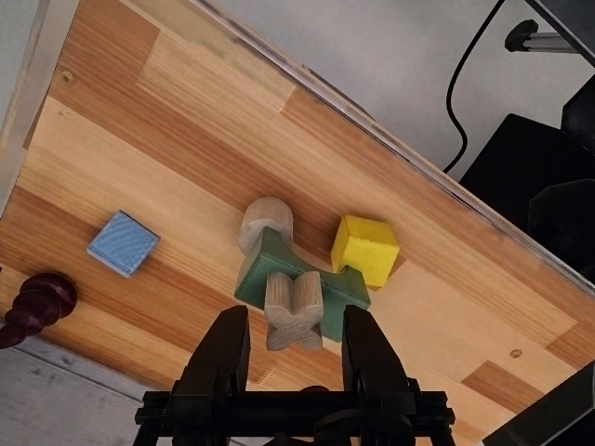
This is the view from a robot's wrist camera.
- how far away is the dark red tiered cone near (53, 296) from the camera in this shot
- The camera is 0.231 m from the dark red tiered cone near (53, 296).
- how far away is the natural wood cylinder near (259, 214) from the camera in this shot
- The camera is 0.197 m from the natural wood cylinder near (259, 214).
- how far away is point (165, 5) from the camera in this shot
- The camera is 0.177 m from point (165, 5).
- how far away is the blue block near (123, 236) from the camera in this shot
- The camera is 0.220 m from the blue block near (123, 236).
- how far away is the yellow block near (375, 245) from the camera in this shot
- The camera is 0.200 m from the yellow block near (375, 245).
- how far away is point (588, 5) from the camera in this shot
- The camera is 0.154 m from point (588, 5).
- How far is point (266, 189) from me, looking through this camera?
- 0.217 m, roughly.
